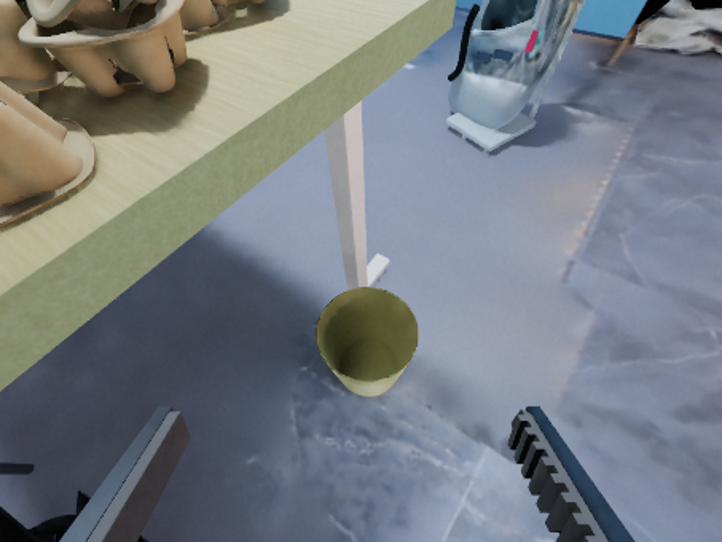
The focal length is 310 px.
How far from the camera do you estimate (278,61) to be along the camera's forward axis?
0.280 m

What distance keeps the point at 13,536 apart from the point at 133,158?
60.5cm

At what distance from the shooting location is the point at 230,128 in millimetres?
225

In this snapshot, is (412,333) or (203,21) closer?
(203,21)

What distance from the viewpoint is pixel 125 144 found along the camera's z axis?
219 mm

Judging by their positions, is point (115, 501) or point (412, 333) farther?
point (412, 333)

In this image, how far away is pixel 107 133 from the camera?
0.228 meters

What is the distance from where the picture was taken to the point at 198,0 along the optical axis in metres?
0.310

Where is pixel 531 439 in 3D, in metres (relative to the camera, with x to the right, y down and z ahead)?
(0.043, 0.044, 0.079)

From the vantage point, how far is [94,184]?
0.645 ft

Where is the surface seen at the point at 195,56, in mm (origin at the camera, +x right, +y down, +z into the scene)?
(-151, -192, 292)

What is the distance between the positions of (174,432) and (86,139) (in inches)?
9.50

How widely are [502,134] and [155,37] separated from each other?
140.8 centimetres

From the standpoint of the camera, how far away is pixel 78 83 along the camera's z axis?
10.76 inches

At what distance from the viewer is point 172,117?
23.7 centimetres

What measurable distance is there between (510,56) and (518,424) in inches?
54.78

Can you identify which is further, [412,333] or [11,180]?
[412,333]
